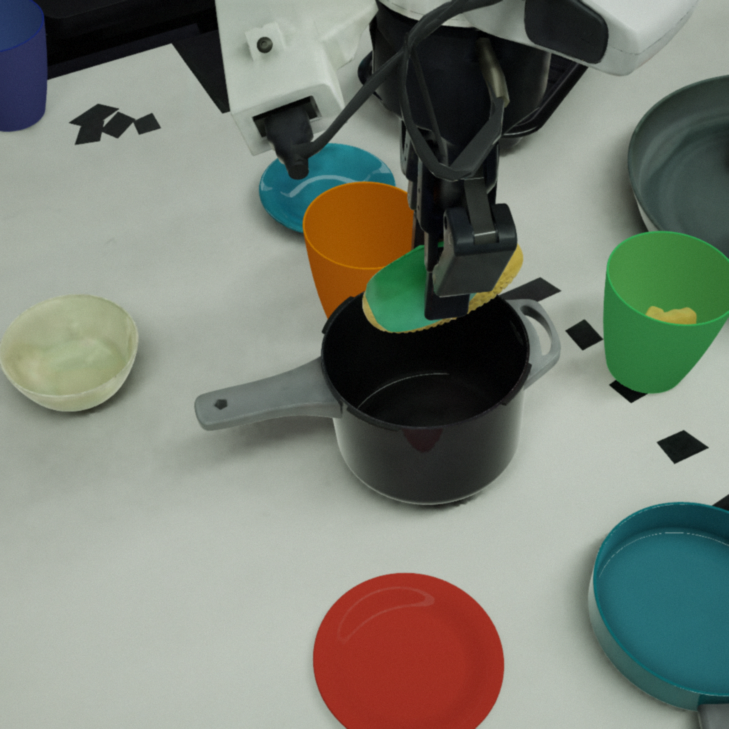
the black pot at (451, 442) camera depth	58.8 cm
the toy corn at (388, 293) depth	56.5 cm
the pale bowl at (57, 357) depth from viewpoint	70.9 cm
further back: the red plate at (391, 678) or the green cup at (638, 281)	the green cup
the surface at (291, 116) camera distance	38.7 cm
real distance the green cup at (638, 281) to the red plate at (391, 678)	29.7 cm
